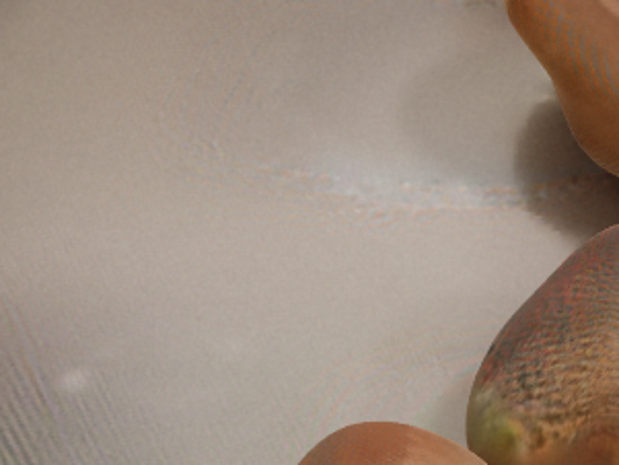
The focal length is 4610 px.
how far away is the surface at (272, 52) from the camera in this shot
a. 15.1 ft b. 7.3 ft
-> b.
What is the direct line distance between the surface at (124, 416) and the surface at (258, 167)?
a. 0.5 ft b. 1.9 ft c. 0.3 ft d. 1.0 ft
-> a.
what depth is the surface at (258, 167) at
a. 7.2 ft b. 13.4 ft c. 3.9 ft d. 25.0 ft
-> a.
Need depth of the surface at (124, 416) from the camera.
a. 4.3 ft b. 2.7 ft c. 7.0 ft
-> c.
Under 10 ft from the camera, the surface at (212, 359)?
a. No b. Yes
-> b.
